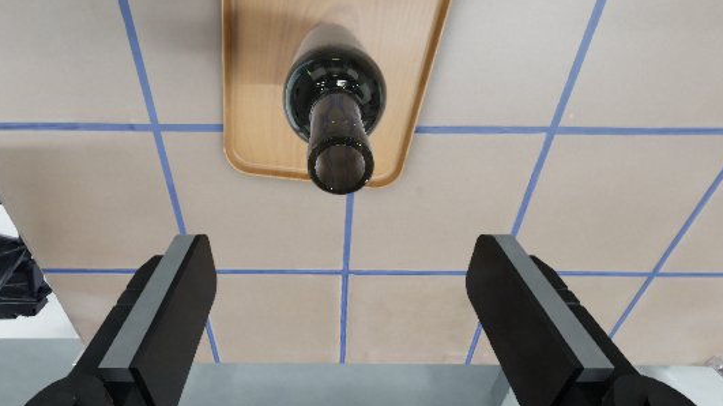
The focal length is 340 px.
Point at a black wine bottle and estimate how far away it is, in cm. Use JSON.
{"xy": [331, 94], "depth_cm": 19.1}
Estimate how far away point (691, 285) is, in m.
0.535
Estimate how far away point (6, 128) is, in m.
0.408
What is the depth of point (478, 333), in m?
0.599
